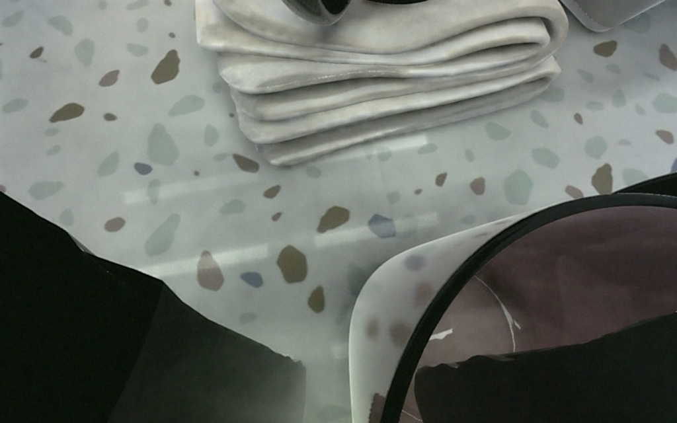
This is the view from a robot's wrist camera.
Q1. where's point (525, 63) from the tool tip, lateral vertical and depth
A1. right by 3.4 inches, then up by 4.3 inches, then forward by 2.4 inches

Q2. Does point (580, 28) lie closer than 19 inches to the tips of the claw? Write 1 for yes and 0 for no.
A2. 1

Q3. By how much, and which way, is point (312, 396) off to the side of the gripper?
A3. left by 0.7 inches

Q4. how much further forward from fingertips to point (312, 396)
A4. 1.2 inches

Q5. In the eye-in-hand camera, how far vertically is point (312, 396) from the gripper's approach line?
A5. down by 1.8 inches

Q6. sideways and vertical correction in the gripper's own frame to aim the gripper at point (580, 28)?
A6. right by 6.0 inches, then up by 5.9 inches

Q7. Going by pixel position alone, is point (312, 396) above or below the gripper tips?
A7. below

